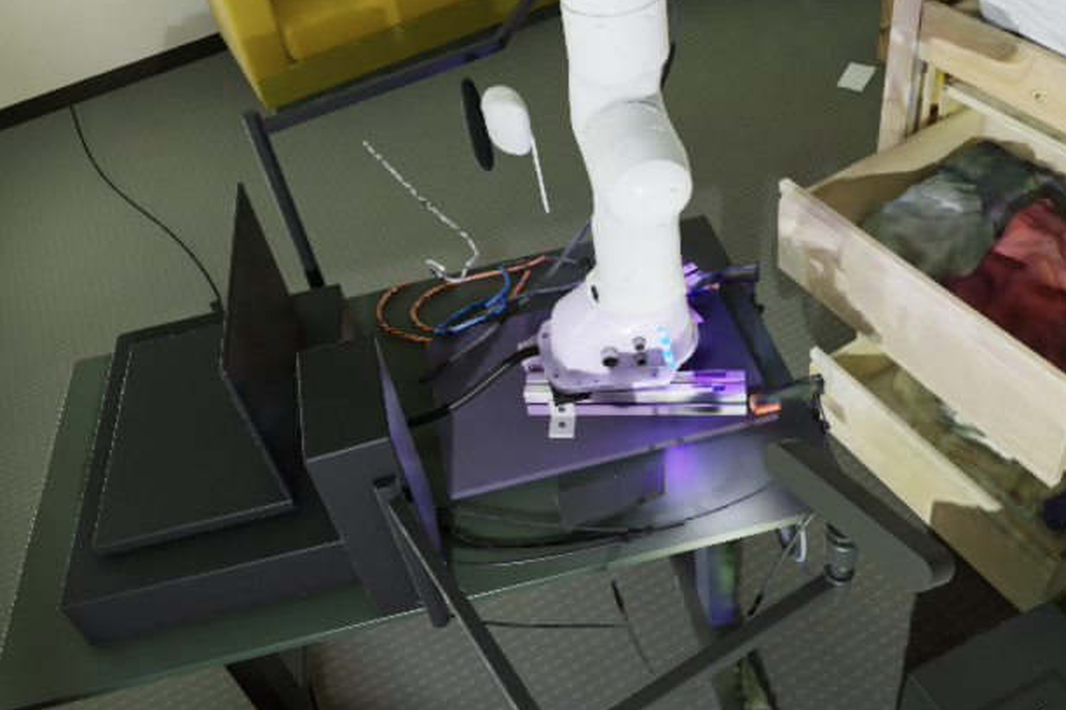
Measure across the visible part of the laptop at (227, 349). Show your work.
Real size ~ 41.9 cm
Endpoints: (192, 533), (254, 213)
Size in pixels = sqrt((254 - 192)**2 + (533 - 213)**2) = 326 px
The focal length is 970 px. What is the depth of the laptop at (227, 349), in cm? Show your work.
Depth = focal length * real size / size in pixels = 970 * 41.9 / 326 = 124.7 cm
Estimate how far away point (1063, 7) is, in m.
1.462
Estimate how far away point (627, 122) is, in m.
1.084
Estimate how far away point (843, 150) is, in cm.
294.9
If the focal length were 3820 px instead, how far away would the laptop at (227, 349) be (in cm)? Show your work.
Depth = focal length * real size / size in pixels = 3820 * 41.9 / 326 = 491.0 cm
